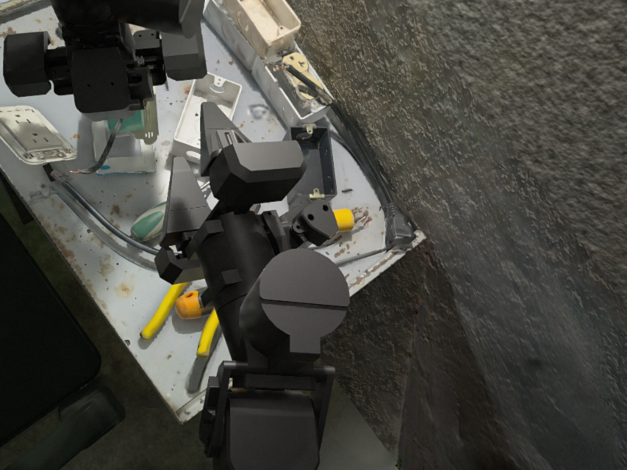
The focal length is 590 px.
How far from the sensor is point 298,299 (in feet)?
1.149

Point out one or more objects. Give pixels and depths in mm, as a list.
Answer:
- yellow handled pliers (167, 306): 683 mm
- black cord (403, 230): 773 mm

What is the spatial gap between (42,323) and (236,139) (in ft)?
1.903

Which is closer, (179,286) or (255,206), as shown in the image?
(179,286)

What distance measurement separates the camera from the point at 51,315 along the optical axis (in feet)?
2.876

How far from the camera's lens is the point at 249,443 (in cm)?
37.4

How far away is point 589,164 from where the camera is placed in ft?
1.789

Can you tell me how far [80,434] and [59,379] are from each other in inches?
8.20

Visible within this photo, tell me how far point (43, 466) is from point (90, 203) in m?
0.298

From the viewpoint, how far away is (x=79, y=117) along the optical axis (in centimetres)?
72.9

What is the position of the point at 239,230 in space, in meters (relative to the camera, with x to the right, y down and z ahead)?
(-0.055, -0.003, 0.439)

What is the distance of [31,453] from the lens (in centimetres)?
65.7

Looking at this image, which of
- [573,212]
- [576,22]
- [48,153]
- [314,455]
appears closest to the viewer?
[314,455]

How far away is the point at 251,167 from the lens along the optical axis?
0.386m

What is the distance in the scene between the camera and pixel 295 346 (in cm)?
33.9

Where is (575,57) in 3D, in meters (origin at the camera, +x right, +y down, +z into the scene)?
(0.224, -0.151, 0.498)

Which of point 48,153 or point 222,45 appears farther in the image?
point 222,45

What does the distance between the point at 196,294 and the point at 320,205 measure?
273 mm
